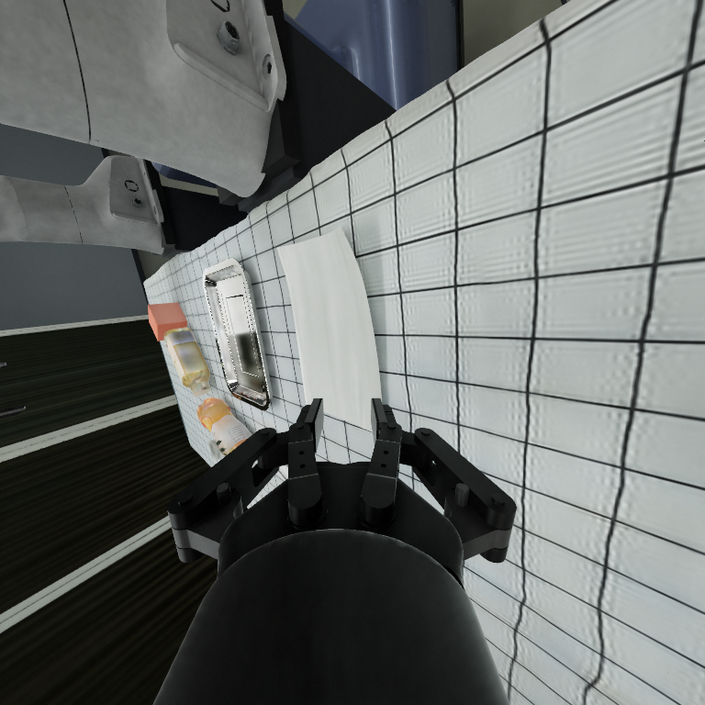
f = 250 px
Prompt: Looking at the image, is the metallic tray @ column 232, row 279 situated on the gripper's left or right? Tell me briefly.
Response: My answer: left.

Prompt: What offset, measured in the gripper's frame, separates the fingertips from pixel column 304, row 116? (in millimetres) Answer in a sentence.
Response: I'd say 50 millimeters to the left, 273 millimeters up and 168 millimeters forward.

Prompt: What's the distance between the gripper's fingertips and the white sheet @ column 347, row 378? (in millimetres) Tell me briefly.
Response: About 105 millimeters straight-line.

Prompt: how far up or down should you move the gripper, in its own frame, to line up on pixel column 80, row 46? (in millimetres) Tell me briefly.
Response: Shift 249 millimeters up.

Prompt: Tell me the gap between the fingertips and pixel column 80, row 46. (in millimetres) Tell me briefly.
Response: 311 millimeters.

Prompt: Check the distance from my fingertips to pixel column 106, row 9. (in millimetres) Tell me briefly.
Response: I estimate 329 millimeters.

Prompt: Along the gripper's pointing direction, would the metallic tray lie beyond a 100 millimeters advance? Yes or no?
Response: yes

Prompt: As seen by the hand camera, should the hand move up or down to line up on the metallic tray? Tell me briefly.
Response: In the picture, up.

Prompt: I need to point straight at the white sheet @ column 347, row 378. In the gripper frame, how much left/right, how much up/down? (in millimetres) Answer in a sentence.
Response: Move the gripper 2 millimeters to the left and 13 millimeters down.

